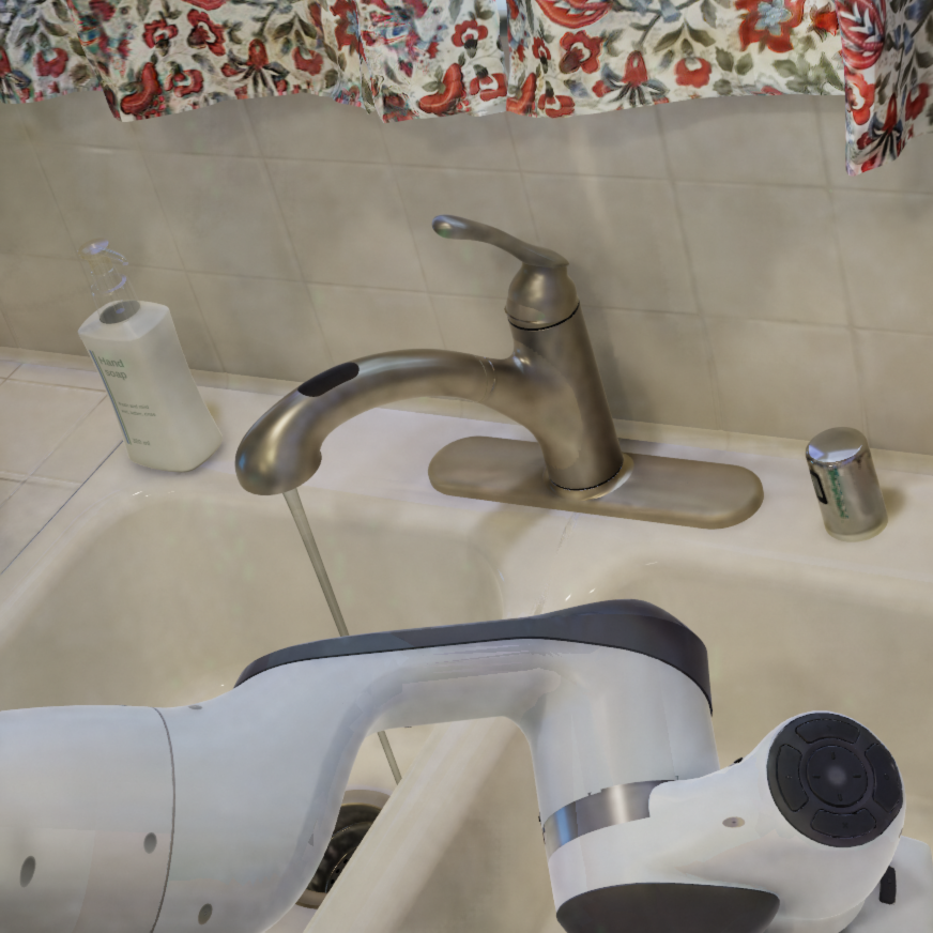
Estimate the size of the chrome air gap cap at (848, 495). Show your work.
True span: about 8.0 cm
Edge pixels: (830, 427), (861, 541)
Span in pixels = sqrt((861 - 830)^2 + (541 - 427)^2) = 118 px
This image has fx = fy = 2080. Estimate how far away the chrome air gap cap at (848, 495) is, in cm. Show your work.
Distance from the camera = focal length * true span / span in pixels = 2080 * 8.0 / 118 = 141.0 cm
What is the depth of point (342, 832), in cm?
161.1
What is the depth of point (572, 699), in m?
1.06
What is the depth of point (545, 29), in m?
1.26
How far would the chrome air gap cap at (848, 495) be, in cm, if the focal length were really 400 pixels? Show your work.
Distance from the camera = focal length * true span / span in pixels = 400 * 8.0 / 118 = 27.1 cm
